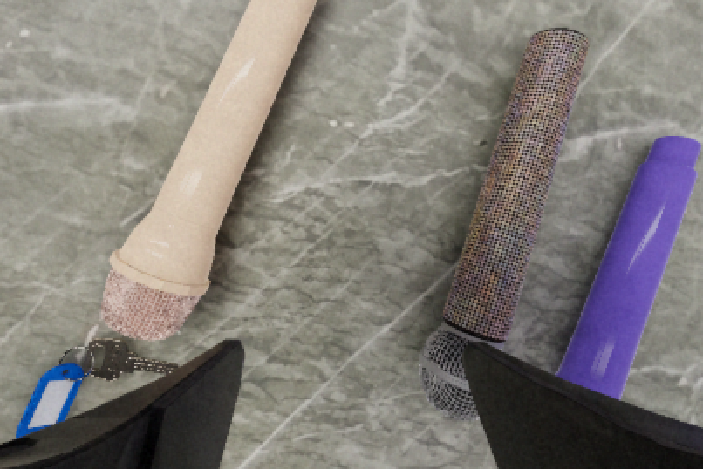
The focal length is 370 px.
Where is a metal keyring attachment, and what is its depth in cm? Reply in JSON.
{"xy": [114, 361], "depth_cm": 21.2}
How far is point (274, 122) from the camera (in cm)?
22.2
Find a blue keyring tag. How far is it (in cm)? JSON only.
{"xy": [58, 403], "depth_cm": 20.6}
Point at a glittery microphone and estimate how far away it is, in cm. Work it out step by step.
Position in the image: (518, 157)
Endpoints: (440, 413), (572, 29)
Apparent size = √((572 - 440)² + (413 - 29)²) = 406 px
Actual size ≈ 23.4 cm
Distance = focal length × actual size / apparent size = 370 × 23.4 / 406 = 21.3 cm
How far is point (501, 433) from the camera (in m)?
0.101
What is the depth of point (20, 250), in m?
0.203
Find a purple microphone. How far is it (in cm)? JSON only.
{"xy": [611, 351], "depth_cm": 22.8}
